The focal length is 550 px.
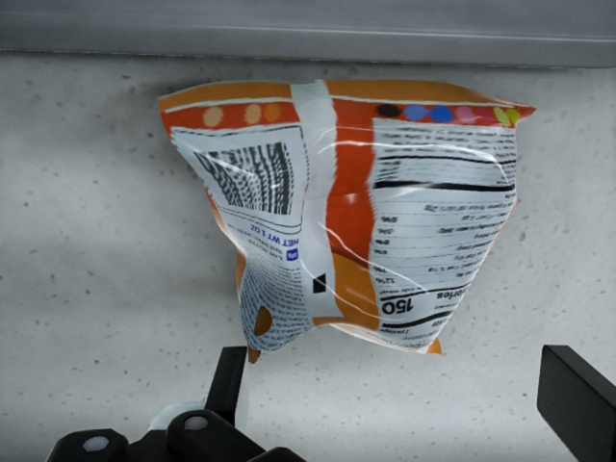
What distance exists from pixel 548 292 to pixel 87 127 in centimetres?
21.7

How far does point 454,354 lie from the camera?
0.927 ft

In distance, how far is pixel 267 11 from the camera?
17.5 centimetres

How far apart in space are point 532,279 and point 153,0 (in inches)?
7.89

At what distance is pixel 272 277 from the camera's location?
0.195m

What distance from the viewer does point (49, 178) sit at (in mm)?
221

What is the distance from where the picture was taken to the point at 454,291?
0.200m

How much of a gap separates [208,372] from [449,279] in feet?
0.478

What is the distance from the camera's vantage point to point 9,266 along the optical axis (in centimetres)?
24.4

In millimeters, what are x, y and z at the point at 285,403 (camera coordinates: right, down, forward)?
(-12, 94, 299)

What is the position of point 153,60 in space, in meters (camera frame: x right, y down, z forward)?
(-0.056, -0.062, 0.197)

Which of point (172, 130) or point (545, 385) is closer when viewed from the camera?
point (545, 385)

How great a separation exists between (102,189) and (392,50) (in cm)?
12.8

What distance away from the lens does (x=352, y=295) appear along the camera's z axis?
187mm

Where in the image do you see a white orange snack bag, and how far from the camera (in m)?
[354, 245], 0.189 m

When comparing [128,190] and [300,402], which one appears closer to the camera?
[128,190]

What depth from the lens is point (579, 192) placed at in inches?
9.14

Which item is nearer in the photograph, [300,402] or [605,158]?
[605,158]
